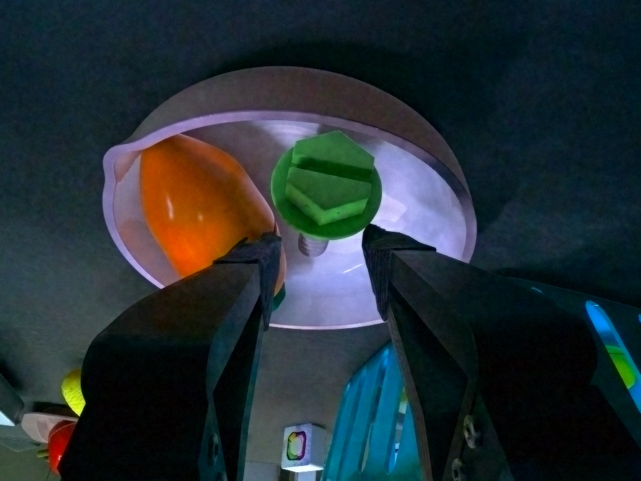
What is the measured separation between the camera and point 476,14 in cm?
11.6

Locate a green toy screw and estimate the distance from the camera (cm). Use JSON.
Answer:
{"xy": [329, 171], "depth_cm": 13.5}

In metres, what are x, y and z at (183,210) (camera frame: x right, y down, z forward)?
(-0.039, -0.008, 0.130)

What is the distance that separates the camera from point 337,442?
11.10 inches

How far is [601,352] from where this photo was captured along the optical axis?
7.27 inches

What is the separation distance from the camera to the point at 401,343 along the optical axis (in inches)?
4.65

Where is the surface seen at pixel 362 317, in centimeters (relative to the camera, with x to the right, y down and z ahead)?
(1.7, 3.2, 19.1)

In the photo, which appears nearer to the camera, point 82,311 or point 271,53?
point 271,53

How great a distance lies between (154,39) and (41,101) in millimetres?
48

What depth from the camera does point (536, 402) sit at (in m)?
0.071

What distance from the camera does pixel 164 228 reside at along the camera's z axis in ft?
0.440

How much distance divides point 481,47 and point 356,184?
0.160 feet

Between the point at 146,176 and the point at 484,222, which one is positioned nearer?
the point at 146,176

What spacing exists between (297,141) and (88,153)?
0.270ft

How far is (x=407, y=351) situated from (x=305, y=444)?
0.356 metres

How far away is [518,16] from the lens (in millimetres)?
115

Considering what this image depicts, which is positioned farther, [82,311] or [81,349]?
[81,349]

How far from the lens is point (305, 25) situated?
0.121 meters
